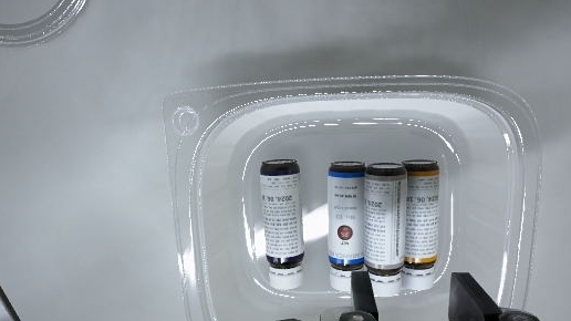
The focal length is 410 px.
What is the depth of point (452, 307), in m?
0.162
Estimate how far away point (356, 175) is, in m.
0.232
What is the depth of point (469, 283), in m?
0.152
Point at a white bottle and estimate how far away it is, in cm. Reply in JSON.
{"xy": [352, 218], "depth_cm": 23.7}
